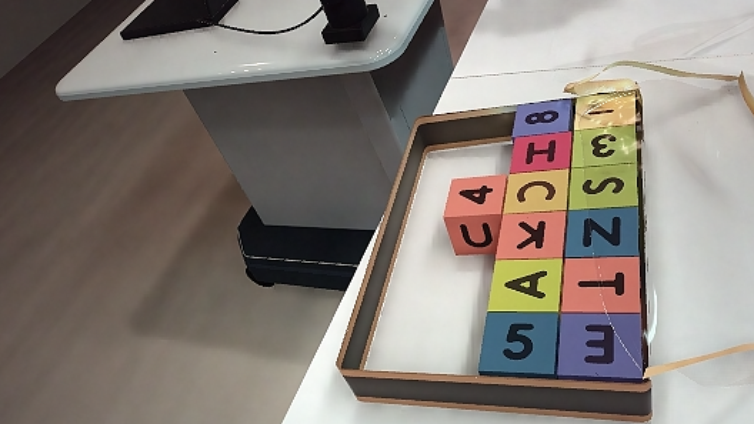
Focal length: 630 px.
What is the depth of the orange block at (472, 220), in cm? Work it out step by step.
True size ~ 7.0 cm
Edge pixels: (467, 255), (479, 177)
Size in the image = sqrt((479 - 467)**2 + (255 - 177)**2) = 79 px
Distance from the camera = focal length * true size / size in the image = 630 * 7.0 / 79 = 55.8 cm
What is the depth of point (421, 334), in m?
0.521
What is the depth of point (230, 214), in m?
2.080
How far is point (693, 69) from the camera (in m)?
0.631
